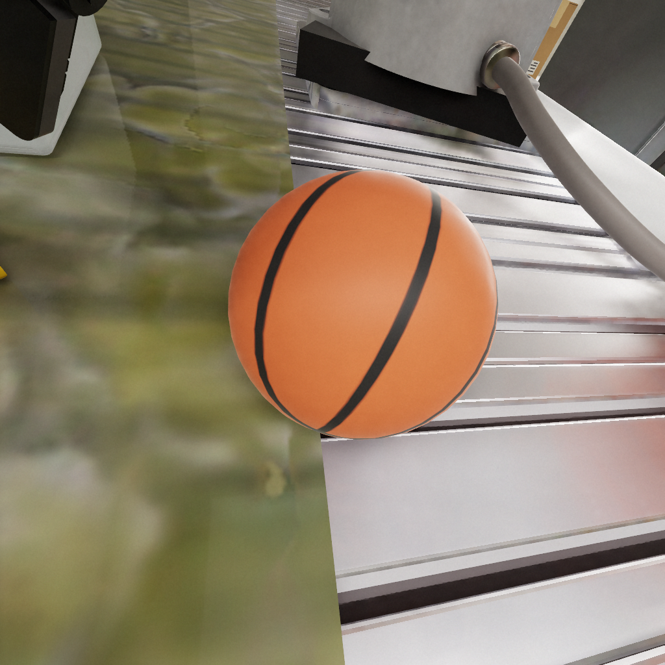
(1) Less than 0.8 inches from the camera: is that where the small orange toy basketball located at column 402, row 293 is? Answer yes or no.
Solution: No
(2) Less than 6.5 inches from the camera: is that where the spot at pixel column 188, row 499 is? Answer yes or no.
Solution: Yes
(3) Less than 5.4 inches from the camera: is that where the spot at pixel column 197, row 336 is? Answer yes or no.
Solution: Yes
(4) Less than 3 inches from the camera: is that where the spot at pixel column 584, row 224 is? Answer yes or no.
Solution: No
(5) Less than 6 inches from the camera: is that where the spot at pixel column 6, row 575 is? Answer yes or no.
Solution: Yes
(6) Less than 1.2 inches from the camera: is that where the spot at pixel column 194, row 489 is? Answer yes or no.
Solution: No
